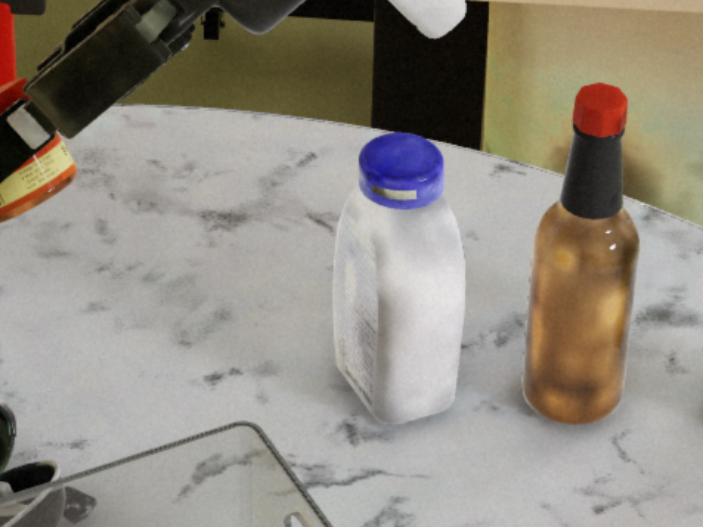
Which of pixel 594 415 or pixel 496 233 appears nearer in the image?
pixel 594 415

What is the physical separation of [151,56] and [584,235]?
0.888ft

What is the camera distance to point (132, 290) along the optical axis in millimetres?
1438

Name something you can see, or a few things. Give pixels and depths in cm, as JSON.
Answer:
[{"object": "white bottle", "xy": [396, 338], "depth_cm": 132.0}, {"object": "brown sauce bottle", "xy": [588, 222], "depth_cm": 129.7}]

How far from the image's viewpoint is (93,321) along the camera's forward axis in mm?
1418

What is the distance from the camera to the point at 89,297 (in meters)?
1.433

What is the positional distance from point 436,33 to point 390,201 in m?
0.163

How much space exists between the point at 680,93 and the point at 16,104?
60.9 cm

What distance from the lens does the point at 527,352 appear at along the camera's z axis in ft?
4.448

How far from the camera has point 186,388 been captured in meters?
1.379

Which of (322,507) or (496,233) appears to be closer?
(322,507)

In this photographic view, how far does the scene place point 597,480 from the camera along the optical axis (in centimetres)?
133.4

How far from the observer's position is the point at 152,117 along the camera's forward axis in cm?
155.9

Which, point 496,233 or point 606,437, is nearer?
point 606,437

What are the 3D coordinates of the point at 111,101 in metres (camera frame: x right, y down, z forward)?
(-0.097, -0.065, 1.128)

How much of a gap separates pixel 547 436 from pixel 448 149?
0.783 ft

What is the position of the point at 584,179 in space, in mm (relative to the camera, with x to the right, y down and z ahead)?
(107, -39, 1284)

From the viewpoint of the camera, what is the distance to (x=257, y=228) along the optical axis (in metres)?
1.482
